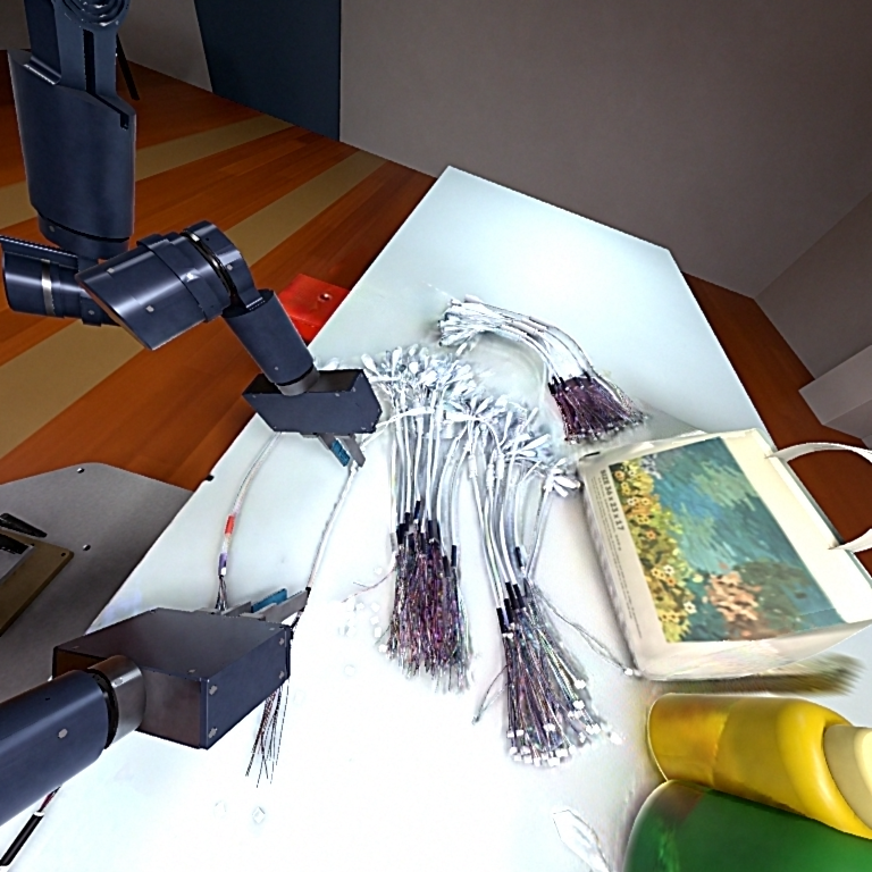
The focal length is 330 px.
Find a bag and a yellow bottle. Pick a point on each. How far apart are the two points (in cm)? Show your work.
Bag: at (748, 564), depth: about 41.8 cm
Yellow bottle: at (746, 763), depth: about 32.2 cm
Offset in the image plane: about 18.1 cm
Depth offset = 41.8 - 32.2 = 9.6 cm
Total distance = sqrt(offset in the image plane^2 + depth offset^2) = sqrt(18.1^2 + 9.6^2) = 20.5 cm
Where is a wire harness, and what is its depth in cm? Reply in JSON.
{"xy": [459, 374], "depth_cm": 70.8}
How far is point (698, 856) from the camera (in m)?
0.29
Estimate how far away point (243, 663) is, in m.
0.23
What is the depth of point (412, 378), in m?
0.68
